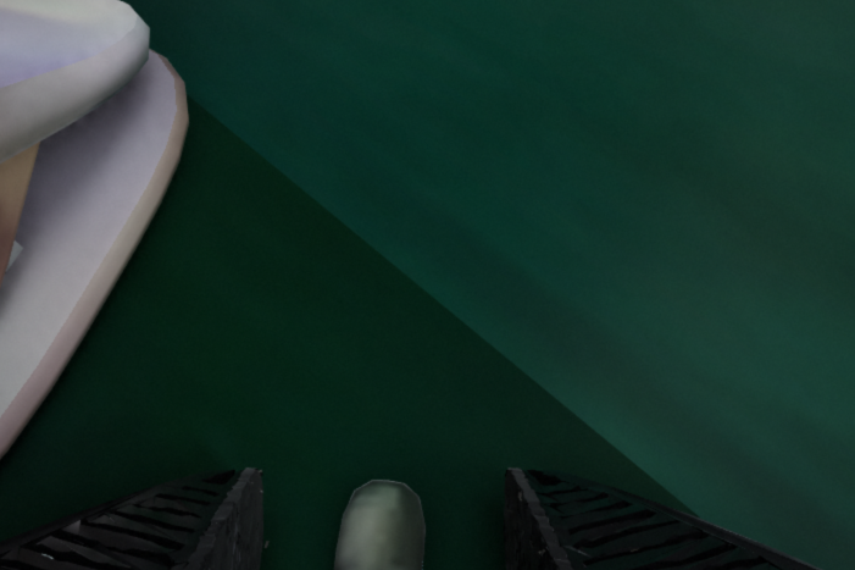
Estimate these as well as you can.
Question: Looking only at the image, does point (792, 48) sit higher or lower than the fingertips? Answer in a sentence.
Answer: Point (792, 48) is higher in the image.

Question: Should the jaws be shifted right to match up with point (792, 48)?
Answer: yes

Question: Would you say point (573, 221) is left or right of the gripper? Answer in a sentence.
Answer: Aligning the TCP with point (573, 221) requires a shift to the right.

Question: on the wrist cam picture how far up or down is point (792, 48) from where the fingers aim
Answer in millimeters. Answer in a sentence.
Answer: From the hand camera's perspective, point (792, 48) is offset from the gripper centerline by 41 mm up.

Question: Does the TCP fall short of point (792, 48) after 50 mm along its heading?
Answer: yes

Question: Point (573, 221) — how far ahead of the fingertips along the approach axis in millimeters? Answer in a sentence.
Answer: To be level with point (573, 221), the gripper must still advance 56 mm.

